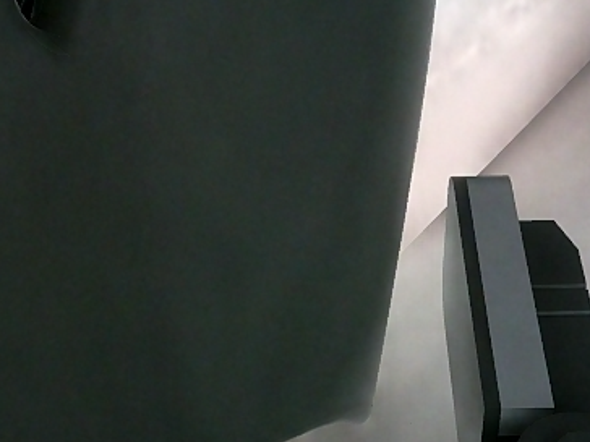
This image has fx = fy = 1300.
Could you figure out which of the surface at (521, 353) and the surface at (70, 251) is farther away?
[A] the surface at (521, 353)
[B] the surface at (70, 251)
A
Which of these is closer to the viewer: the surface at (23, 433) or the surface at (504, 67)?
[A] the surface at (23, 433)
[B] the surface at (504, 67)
A
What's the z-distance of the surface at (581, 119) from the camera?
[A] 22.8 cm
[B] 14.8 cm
A
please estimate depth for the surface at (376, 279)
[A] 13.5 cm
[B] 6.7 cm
A
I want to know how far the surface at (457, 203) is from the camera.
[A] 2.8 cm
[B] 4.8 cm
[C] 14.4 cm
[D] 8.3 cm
C
